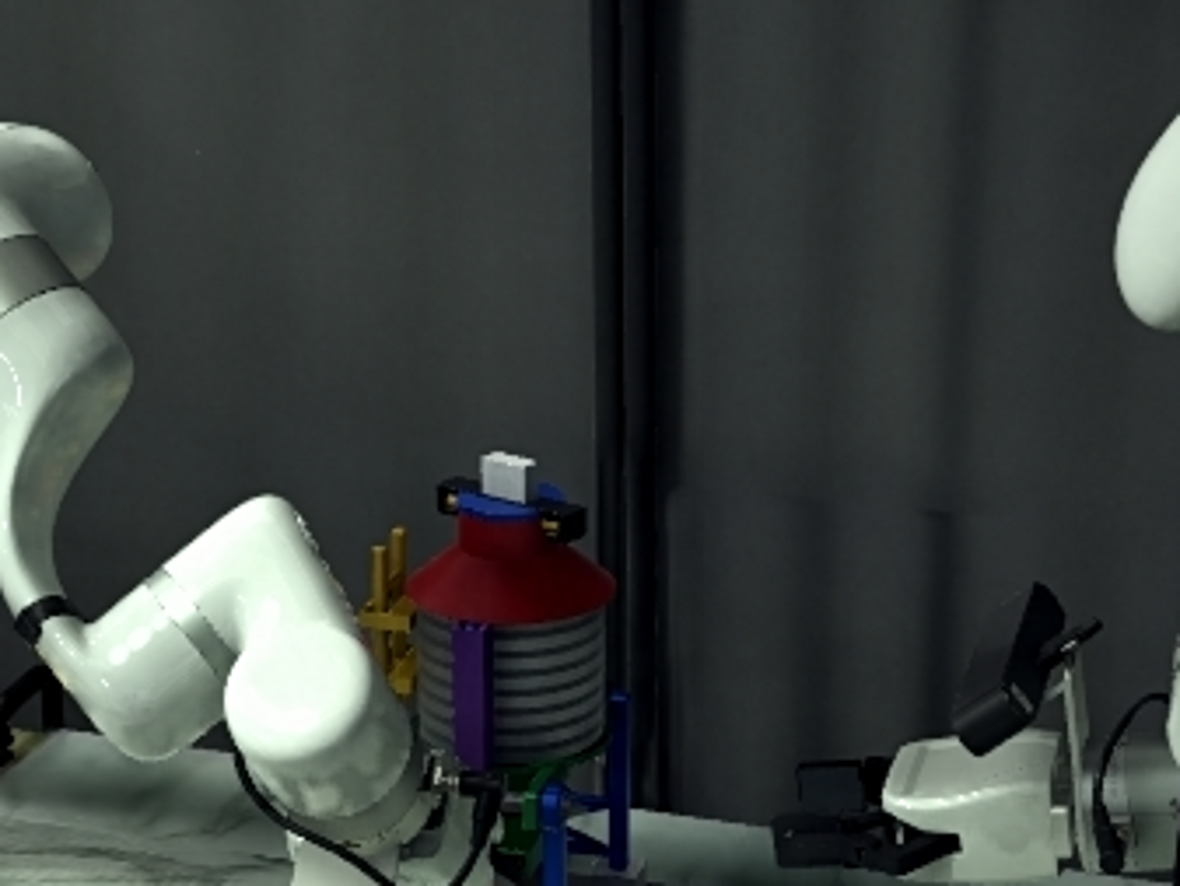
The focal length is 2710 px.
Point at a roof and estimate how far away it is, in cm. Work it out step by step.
Pixel: (477, 583)
Opposite edges: (424, 564), (616, 579)
Size in the image = √((616 - 424)² + (579 - 564)²) = 193 px
True size ≈ 11.4 cm
Depth = focal length · true size / size in the image = 2710 · 11.4 / 193 = 160.1 cm
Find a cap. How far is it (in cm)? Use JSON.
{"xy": [505, 495], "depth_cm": 159.0}
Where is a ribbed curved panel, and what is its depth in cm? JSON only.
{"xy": [530, 719], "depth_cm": 158.9}
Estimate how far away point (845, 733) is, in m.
2.00
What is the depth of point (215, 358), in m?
2.06
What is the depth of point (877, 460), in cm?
192.4
